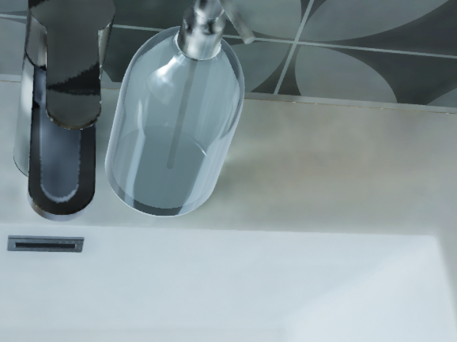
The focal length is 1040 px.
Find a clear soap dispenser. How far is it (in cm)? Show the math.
Location: (164, 79)
Opposite edges: (125, 71), (241, 110)
Size in the image = sqrt((241 - 125)**2 + (110 - 71)**2) = 122 px
True size ~ 7.5 cm
Depth = focal length * true size / size in the image = 1040 * 7.5 / 122 = 63.9 cm
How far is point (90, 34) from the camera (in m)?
0.595
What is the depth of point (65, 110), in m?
0.552
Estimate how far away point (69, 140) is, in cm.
59.6
